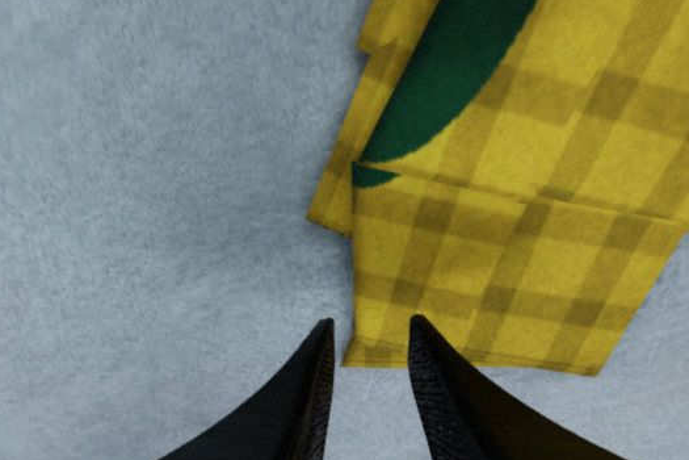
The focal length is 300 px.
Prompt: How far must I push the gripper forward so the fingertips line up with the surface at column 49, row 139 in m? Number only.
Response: 0.044

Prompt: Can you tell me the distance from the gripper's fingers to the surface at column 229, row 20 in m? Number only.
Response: 0.134

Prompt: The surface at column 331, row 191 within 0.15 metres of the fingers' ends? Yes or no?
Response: yes

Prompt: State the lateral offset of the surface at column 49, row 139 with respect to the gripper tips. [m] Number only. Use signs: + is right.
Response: -0.145

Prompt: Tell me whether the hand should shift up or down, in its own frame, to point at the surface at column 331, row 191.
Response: up

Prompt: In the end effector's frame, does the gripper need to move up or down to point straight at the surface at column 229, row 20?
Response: up

